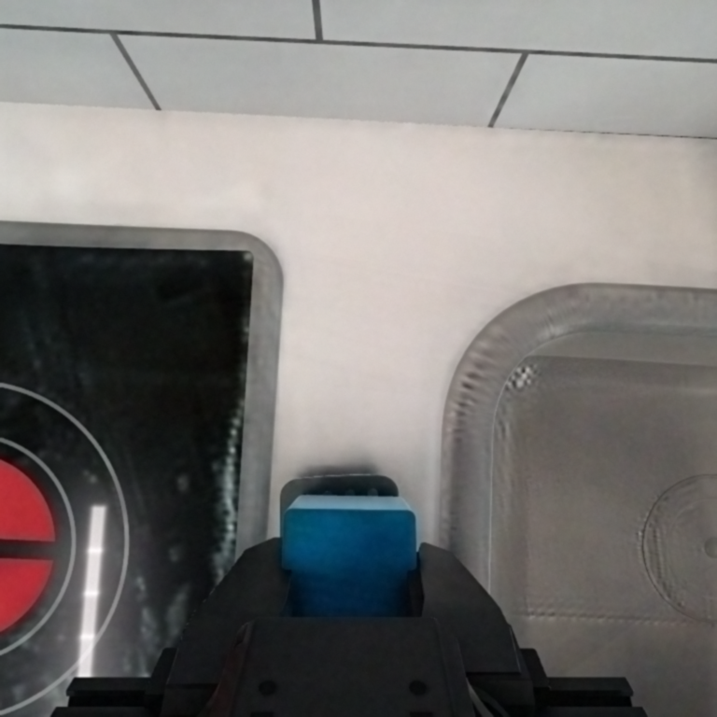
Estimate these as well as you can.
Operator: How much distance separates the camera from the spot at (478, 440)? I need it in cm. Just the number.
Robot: 16.0
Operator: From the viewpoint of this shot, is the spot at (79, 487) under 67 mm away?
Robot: no
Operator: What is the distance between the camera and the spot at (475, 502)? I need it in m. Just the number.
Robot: 0.159
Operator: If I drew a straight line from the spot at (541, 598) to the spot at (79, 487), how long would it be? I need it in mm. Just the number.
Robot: 174
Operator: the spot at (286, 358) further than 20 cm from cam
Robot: no
